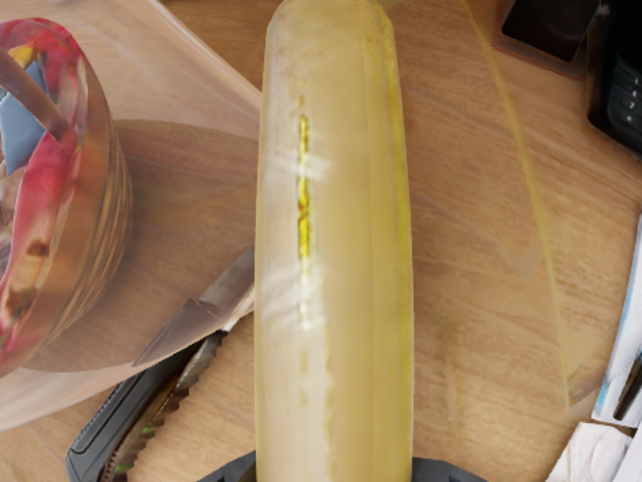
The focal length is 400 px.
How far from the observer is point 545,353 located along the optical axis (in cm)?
16.5

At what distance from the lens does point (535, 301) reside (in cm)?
17.0

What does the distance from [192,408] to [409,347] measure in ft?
0.43

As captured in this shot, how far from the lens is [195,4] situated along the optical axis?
22.7 centimetres

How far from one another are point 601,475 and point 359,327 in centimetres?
17.1

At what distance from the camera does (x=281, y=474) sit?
8.2cm

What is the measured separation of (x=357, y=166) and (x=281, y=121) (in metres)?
0.02

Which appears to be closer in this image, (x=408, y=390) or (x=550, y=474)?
(x=408, y=390)

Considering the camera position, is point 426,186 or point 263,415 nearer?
point 263,415

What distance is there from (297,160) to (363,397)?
5.7 centimetres

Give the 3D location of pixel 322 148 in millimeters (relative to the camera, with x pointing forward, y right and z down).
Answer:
(94, 0, -22)

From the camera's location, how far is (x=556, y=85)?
0.19 meters

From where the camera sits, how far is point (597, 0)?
0.474 ft

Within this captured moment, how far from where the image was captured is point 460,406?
165mm

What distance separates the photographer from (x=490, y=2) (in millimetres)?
205

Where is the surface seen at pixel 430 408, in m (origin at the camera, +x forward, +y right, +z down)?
(0.166, 0.050, 0.075)
